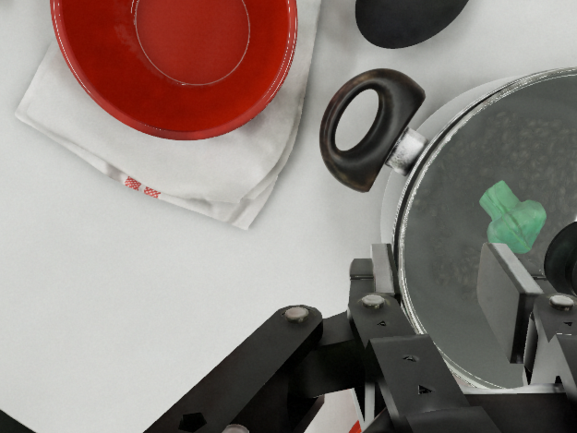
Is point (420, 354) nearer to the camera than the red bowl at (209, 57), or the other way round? Point (420, 354)
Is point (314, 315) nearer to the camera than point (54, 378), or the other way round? Point (314, 315)
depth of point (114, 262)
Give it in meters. Roughly 0.481 meters
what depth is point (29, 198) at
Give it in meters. Roughly 0.471 meters
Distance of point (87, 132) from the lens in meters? Roughly 0.432 meters
